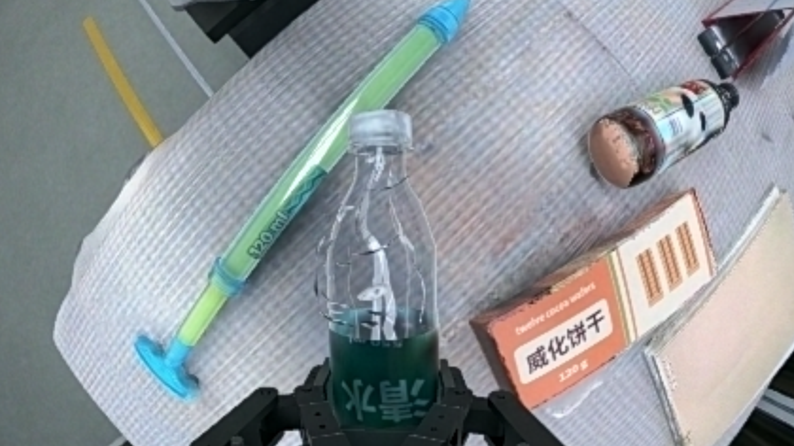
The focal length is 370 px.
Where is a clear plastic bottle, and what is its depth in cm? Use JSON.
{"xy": [373, 348], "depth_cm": 15.6}
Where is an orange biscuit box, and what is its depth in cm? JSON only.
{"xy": [522, 358], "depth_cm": 24.1}
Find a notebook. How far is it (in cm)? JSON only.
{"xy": [760, 208], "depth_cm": 27.7}
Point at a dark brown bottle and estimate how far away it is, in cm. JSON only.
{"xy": [651, 142], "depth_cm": 21.9}
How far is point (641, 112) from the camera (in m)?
0.227
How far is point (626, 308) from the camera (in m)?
0.244
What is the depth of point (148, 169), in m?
0.271
